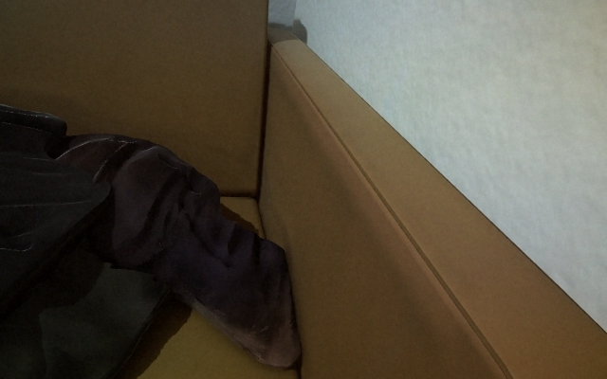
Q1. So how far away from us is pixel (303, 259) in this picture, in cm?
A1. Estimated at 41.1cm.

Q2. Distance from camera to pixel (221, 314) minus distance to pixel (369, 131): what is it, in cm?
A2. Depth difference is 6.9cm.

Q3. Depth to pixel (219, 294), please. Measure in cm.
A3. Roughly 40.9cm.

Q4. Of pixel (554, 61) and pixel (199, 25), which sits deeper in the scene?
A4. That would be pixel (199, 25).

